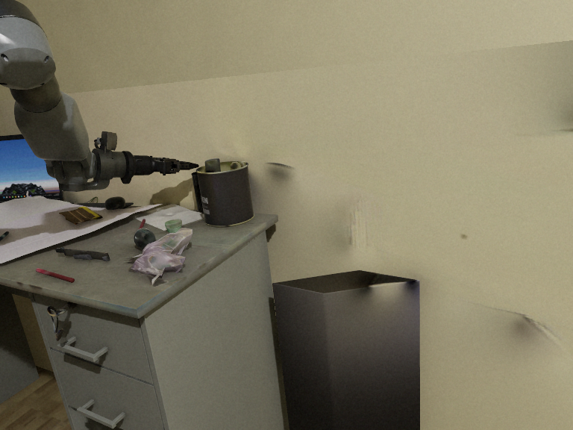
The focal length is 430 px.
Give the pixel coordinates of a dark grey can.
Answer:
[236, 202]

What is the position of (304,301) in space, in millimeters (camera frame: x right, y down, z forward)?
(42, 198, 983)

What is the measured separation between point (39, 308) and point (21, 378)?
1.292 m

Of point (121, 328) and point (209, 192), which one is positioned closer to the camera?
point (121, 328)

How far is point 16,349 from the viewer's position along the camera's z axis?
6.172 ft

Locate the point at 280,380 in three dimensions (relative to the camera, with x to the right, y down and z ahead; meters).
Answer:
(-0.018, 0.457, 1.196)

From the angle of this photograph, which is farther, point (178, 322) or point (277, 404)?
point (277, 404)

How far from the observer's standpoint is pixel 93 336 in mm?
845

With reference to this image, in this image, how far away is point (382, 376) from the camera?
3.375 feet

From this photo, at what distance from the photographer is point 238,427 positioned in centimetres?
102.8

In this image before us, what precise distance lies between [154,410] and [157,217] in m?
0.529

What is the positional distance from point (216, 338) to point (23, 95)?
0.582 m

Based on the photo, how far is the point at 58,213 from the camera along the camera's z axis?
1330 mm

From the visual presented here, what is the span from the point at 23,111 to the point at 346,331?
77.2cm

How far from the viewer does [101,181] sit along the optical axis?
100.2 centimetres

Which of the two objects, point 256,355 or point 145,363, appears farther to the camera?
point 256,355

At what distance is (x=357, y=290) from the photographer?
953 millimetres

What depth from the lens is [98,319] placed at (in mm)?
817

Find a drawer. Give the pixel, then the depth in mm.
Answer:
[124,411], 880 mm

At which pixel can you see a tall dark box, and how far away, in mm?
(336, 387), 1022 mm
